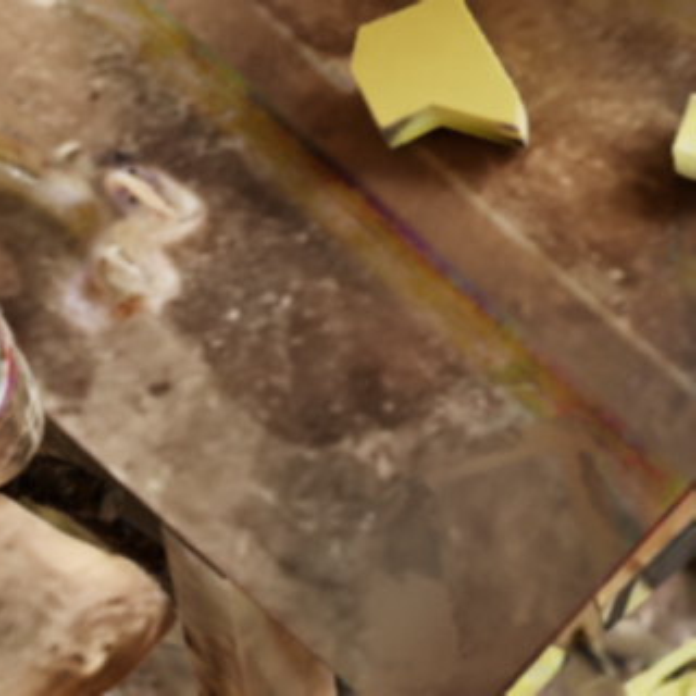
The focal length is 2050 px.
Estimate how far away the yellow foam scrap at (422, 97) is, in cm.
101.8
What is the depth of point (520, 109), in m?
1.02
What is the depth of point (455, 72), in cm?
103.0
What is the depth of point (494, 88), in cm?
101.9
